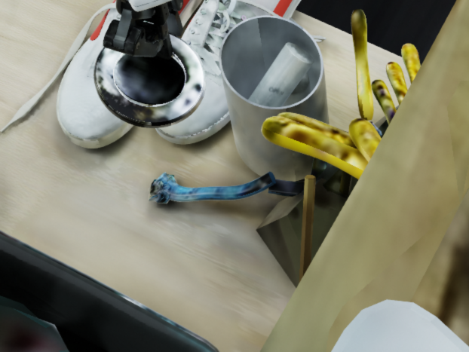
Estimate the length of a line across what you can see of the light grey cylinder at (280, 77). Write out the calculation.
True size ~ 3.0 cm
Edges: (268, 69), (295, 88)
Size in pixels = sqrt((295 - 268)**2 + (88 - 69)**2) = 33 px
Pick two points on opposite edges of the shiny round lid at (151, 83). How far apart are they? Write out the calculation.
True size ~ 9.2 cm
Edges: (98, 95), (205, 72)
Size in pixels = sqrt((205 - 98)**2 + (95 - 72)**2) = 109 px
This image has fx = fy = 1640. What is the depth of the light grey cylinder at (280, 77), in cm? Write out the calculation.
Distance from the camera = focal length * true size / size in pixels = 1640 * 3.0 / 33 = 149.1 cm
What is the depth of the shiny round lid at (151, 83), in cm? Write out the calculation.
Distance from the camera = focal length * true size / size in pixels = 1640 * 9.2 / 109 = 138.4 cm
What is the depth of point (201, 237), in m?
1.558
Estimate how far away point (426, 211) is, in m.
1.201
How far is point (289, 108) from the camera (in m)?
1.452
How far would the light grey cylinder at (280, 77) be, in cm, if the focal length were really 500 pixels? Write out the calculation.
Distance from the camera = focal length * true size / size in pixels = 500 * 3.0 / 33 = 45.5 cm
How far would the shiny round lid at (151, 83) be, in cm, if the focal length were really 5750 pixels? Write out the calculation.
Distance from the camera = focal length * true size / size in pixels = 5750 * 9.2 / 109 = 485.3 cm
